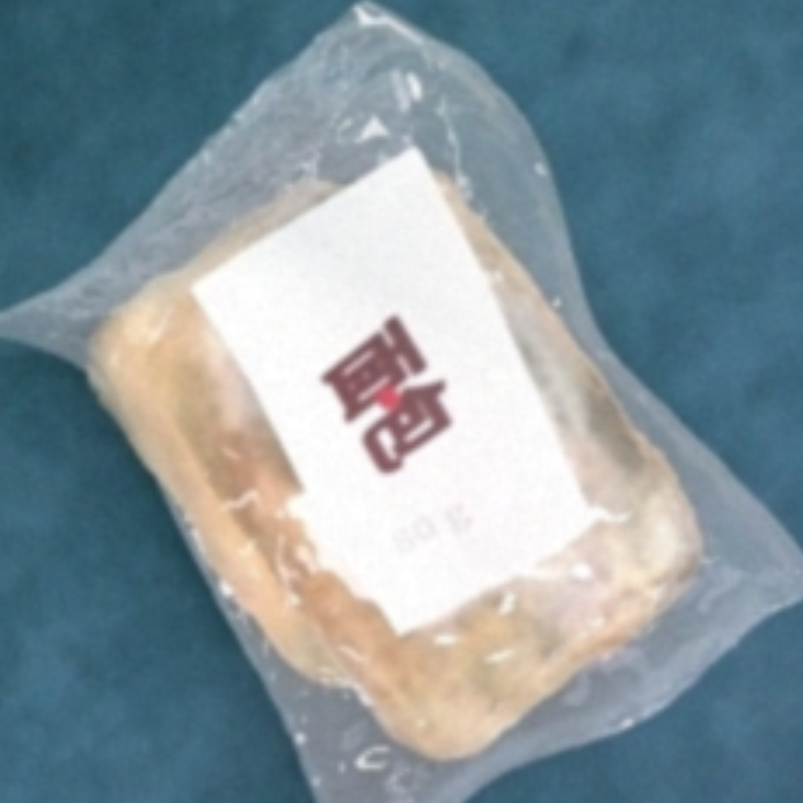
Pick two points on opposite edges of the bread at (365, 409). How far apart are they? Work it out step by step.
Real size ≈ 13.1 cm
Endpoints: (194, 159), (592, 739)
Apparent size = sqrt((592 - 194)^2 + (739 - 159)^2) = 703 px
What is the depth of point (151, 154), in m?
0.208
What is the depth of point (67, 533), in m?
0.206
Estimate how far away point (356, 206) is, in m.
0.158
